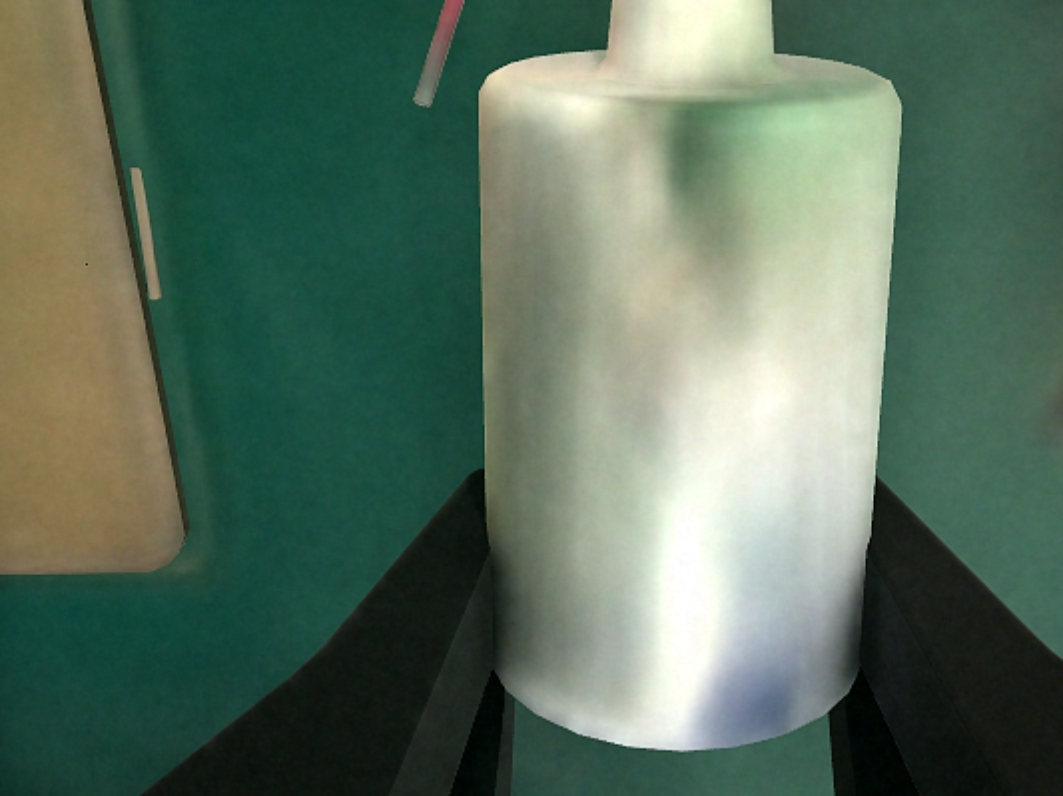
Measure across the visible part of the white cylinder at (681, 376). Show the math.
Physical span: about 2.5 cm
Edge pixels: (482, 376), (883, 376)
Apparent span = 883 - 482 = 401 px
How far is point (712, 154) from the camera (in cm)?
7.5
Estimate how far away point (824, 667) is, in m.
0.090
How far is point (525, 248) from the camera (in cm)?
8.1
